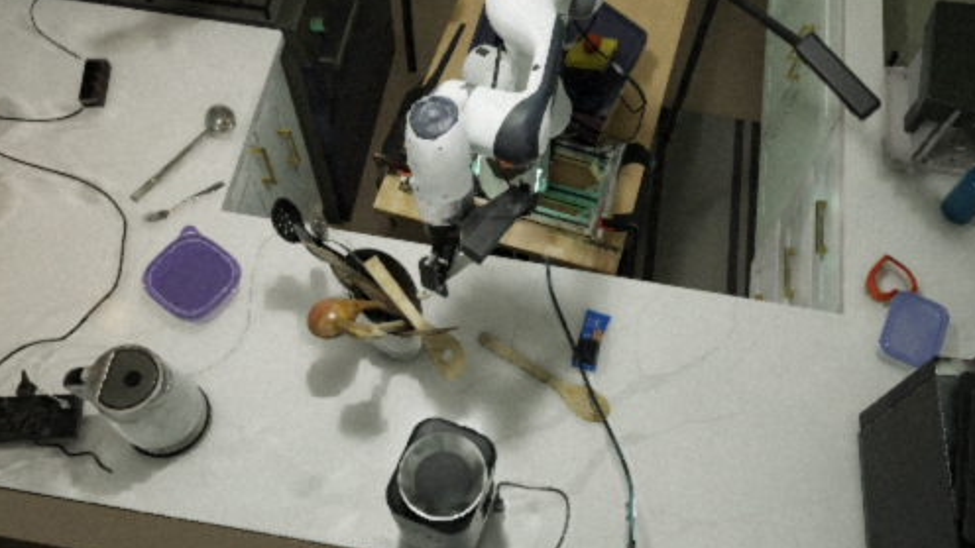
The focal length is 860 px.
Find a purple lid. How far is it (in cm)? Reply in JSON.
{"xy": [168, 277], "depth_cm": 169.5}
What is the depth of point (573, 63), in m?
1.972
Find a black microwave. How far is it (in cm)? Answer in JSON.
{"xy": [917, 539], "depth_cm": 138.9}
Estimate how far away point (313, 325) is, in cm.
149.5
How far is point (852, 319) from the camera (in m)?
1.783
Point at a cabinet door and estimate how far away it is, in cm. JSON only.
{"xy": [781, 158], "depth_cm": 263.0}
